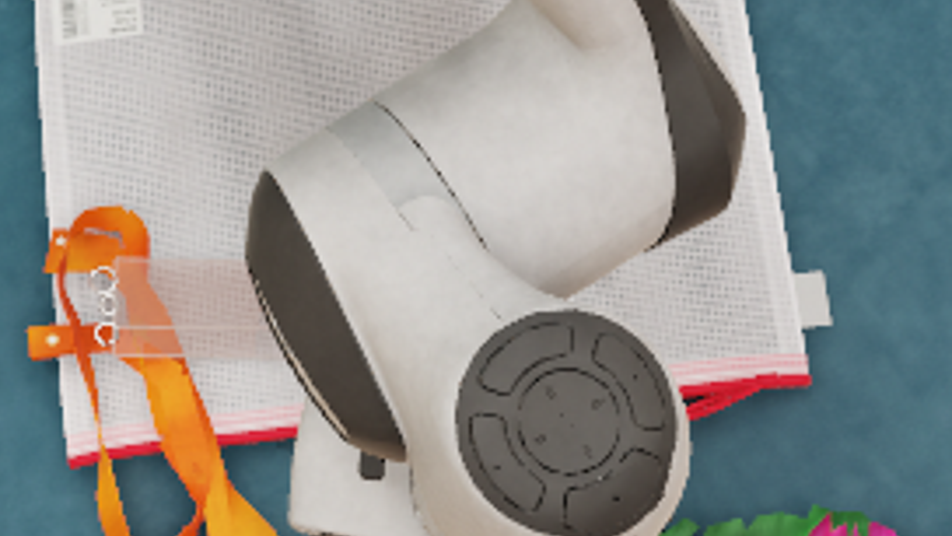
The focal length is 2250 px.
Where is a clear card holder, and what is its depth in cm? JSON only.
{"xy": [190, 299], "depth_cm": 106.8}
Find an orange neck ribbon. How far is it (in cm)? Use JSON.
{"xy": [183, 418], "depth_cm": 104.9}
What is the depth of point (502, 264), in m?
0.749
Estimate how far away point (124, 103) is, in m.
1.115
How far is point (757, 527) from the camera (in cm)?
101.2
